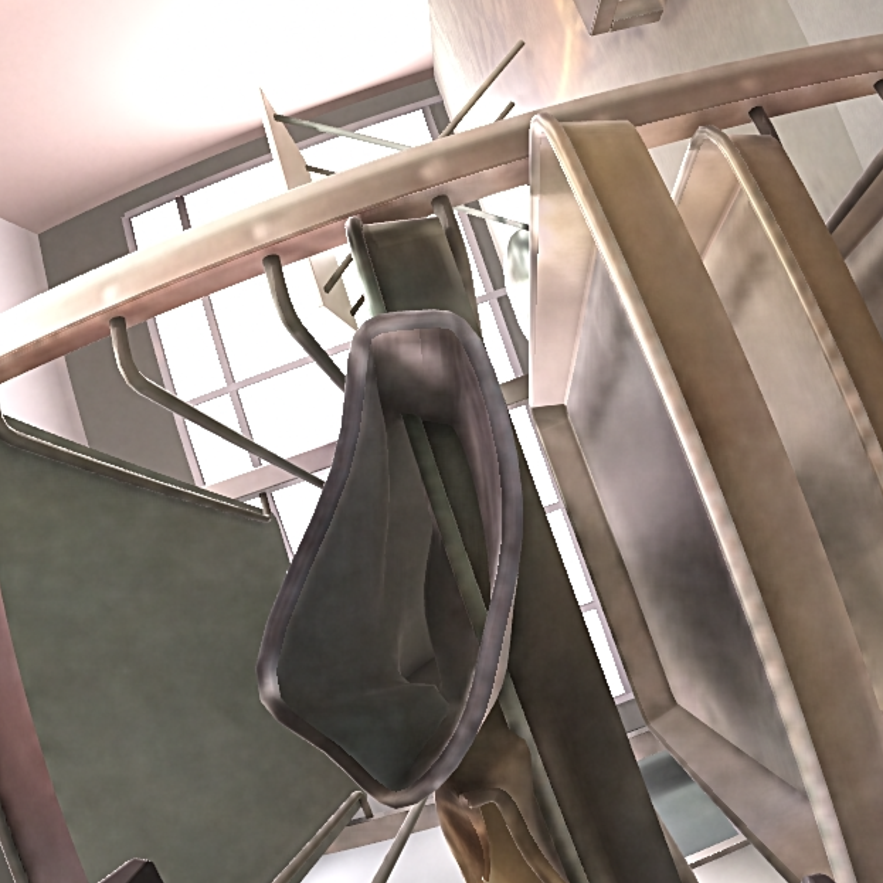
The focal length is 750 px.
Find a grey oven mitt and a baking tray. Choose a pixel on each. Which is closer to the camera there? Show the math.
Grey oven mitt: at (326, 654), depth ≈ 25.2 cm
Baking tray: at (722, 615), depth ≈ 45.8 cm
Comparison: 25.2 < 45.8
Answer: grey oven mitt
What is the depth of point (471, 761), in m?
0.261
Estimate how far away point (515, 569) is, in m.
0.245
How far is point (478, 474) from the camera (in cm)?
30.3
